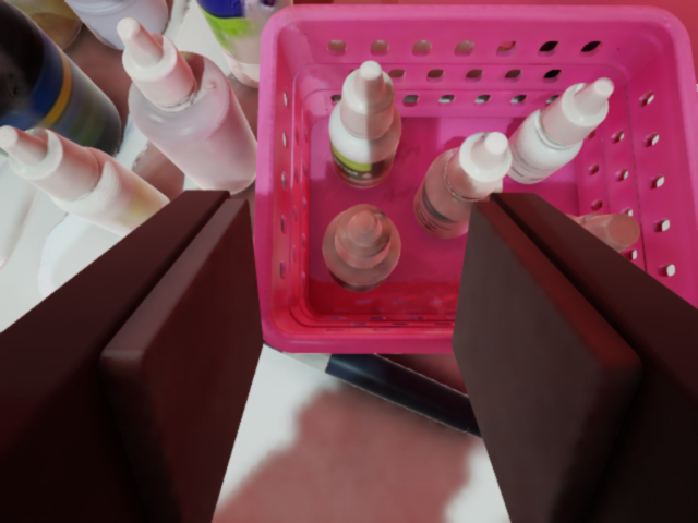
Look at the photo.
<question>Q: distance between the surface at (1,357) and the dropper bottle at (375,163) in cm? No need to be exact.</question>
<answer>About 15 cm.</answer>
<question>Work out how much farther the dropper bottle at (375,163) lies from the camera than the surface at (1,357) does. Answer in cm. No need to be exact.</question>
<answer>Around 14 cm, I think.</answer>
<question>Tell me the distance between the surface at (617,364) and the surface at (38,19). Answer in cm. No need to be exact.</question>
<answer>Around 26 cm.</answer>
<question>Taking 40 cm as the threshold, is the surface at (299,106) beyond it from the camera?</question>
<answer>nope</answer>
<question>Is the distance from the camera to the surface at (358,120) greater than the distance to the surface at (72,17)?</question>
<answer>nope</answer>
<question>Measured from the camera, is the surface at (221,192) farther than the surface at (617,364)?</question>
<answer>yep</answer>
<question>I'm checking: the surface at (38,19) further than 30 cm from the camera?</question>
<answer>nope</answer>
